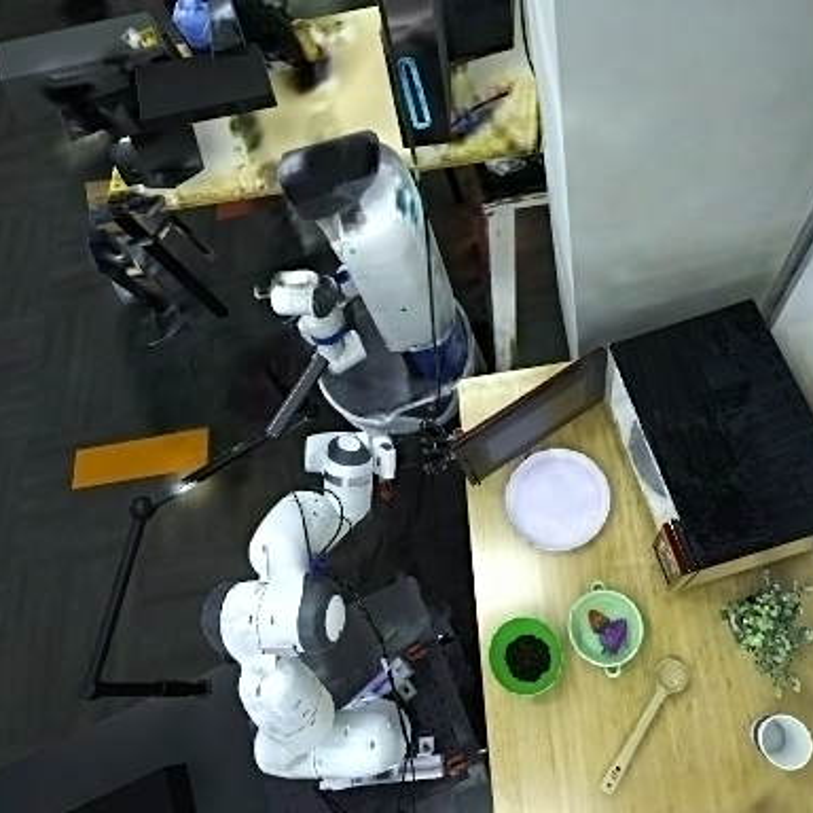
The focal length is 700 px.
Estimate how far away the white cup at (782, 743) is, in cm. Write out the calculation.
Actual size ≈ 10.3 cm
Opposite edges: (782, 715), (782, 768)
Size in pixels = 768 − 715 = 53 px
Depth = focal length × actual size / size in pixels = 700 × 10.3 / 53 = 136.0 cm
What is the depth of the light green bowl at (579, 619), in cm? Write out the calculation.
Actual size ≈ 15.7 cm
Opposite edges: (583, 658), (626, 599)
Size in pixels = √((626 − 583)² + (658 − 599)²) = 73 px
Depth = focal length × actual size / size in pixels = 700 × 15.7 / 73 = 150.5 cm
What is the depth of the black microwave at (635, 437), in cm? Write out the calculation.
Actual size ≈ 50.4 cm
Opposite edges: (590, 351), (710, 580)
Size in pixels = √((710 − 590)² + (580 − 351)²) = 259 px
Depth = focal length × actual size / size in pixels = 700 × 50.4 / 259 = 136.2 cm
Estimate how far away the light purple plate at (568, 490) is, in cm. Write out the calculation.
Actual size ≈ 24.6 cm
Opposite edges: (520, 535), (594, 461)
Size in pixels = √((594 − 520)² + (535 − 461)²) = 105 px
Depth = focal length × actual size / size in pixels = 700 × 24.6 / 105 = 164.0 cm
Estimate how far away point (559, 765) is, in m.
1.451
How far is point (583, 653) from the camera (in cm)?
149.1
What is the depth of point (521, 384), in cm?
178.0
